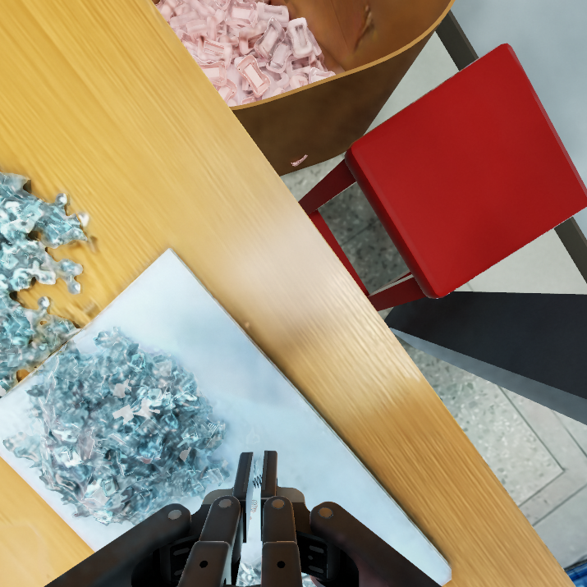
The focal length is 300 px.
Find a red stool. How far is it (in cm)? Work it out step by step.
Pixel: (435, 174)
Endpoints: (397, 113), (497, 263)
Size in pixels = sqrt((497 - 397)**2 + (263 - 113)**2) = 180 px
Actual size ~ 28.2 cm
Depth = focal length * actual size / size in pixels = 300 * 28.2 / 180 = 47.0 cm
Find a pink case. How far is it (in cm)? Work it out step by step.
Pixel: (210, 51)
Endpoints: (197, 46), (231, 57)
Size in pixels = sqrt((231 - 197)**2 + (57 - 46)**2) = 36 px
Actual size ~ 8.6 cm
Depth = focal length * actual size / size in pixels = 300 * 8.6 / 36 = 71.7 cm
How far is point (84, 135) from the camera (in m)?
0.198
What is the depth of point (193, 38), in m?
0.784
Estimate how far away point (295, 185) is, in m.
0.904
